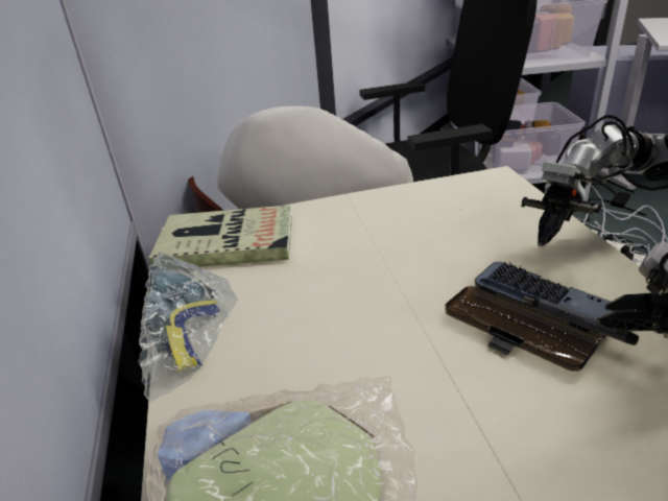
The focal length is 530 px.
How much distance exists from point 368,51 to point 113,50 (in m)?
1.329

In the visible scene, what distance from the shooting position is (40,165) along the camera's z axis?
73.1cm

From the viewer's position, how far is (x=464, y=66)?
200.5cm

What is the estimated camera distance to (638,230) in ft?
7.869

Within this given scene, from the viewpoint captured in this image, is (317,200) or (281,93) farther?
(281,93)

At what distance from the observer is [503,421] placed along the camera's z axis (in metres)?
0.642

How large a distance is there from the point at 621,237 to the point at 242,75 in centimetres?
180.5

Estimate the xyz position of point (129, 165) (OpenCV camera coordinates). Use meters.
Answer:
(-0.480, -0.200, 1.241)

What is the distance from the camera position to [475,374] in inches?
27.90

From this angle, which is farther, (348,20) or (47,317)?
(348,20)

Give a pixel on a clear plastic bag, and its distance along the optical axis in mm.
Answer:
[176,317], 762 mm

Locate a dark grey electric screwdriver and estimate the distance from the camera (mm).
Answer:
[575, 316], 740 mm

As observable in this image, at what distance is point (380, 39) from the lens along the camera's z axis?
2.290 m

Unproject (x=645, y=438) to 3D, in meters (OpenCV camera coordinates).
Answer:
(0.358, 0.216, 0.606)

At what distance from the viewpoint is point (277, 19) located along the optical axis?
5.510 ft

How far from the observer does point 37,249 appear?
0.661 m

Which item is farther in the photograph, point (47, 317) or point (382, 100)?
point (382, 100)

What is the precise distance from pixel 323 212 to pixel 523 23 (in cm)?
100.9

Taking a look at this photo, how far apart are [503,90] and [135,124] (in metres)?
1.181
